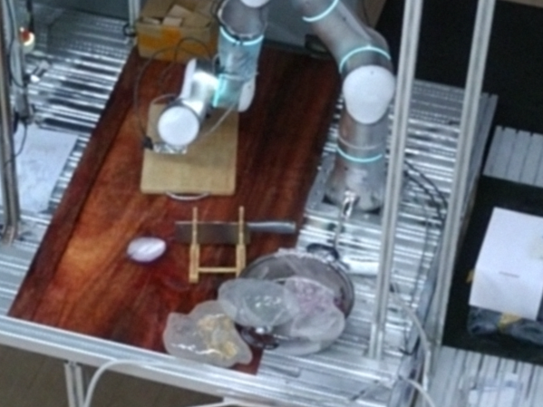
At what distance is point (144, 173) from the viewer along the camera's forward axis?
12.438 feet

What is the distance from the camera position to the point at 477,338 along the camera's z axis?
3565 mm

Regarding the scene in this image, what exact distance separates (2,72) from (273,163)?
839mm

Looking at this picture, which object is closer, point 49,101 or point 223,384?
point 223,384

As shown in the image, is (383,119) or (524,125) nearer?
(383,119)

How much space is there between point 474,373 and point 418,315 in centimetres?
19.0

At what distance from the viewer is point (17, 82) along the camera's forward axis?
3863mm

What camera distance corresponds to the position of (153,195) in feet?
12.331

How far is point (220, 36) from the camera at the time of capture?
3.434 meters

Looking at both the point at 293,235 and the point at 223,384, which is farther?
the point at 293,235

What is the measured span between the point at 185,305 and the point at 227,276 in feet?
0.451

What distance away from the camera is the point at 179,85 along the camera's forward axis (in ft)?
13.385

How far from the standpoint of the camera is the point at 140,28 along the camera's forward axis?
4.075m

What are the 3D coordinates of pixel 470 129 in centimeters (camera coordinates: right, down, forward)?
(39.8, -14.8, 295.8)

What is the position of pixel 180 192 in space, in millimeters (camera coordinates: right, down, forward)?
(-229, -27, 3762)

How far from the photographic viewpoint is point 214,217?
3706 millimetres

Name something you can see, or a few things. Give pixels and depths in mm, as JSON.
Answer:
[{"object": "knife", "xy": [223, 229], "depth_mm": 3572}, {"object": "plastic bag", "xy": [188, 332], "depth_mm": 3335}, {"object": "white cardboard box", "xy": [530, 245], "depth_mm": 3543}]

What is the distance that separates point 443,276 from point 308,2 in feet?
2.276
